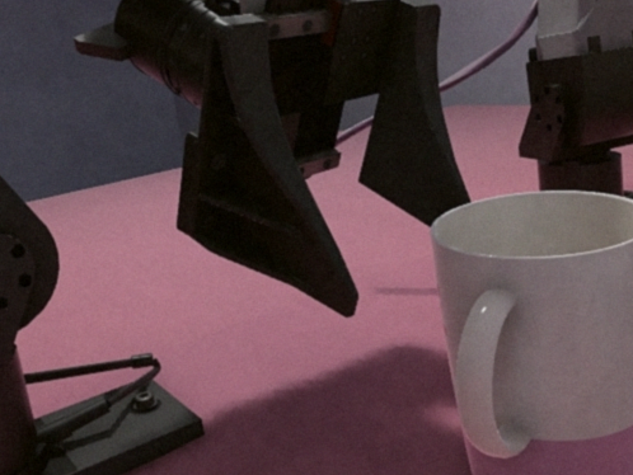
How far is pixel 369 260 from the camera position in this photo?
2.092 ft

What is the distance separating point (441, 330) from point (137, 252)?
39.5 cm

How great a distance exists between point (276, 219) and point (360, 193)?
592mm

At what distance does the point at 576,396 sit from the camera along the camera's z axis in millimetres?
259

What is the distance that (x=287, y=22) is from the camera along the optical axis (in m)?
0.316

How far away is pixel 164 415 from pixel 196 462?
4.0 centimetres

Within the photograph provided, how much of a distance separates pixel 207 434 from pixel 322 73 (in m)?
0.192

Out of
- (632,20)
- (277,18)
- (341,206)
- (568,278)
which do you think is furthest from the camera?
(341,206)

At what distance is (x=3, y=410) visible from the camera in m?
0.340

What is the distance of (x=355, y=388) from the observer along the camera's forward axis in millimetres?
410

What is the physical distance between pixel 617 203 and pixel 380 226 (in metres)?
0.447

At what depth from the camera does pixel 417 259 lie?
2.048 ft

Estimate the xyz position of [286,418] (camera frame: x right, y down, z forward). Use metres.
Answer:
(-0.015, 0.093, 0.390)

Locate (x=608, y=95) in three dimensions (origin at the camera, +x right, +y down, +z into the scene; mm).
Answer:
(204, -99, 522)

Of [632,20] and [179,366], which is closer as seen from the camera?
[179,366]

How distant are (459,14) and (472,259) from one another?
1.535 metres

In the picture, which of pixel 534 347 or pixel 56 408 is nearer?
pixel 534 347

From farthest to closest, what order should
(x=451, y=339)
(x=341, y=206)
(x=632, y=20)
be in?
(x=341, y=206) → (x=632, y=20) → (x=451, y=339)

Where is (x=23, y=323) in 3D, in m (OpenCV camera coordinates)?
(-0.131, 0.038, 0.336)

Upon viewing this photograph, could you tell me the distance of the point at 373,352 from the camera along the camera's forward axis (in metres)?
0.453

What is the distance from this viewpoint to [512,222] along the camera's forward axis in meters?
0.321

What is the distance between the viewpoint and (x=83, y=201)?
109.0 cm

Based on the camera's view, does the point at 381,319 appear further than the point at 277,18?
Yes
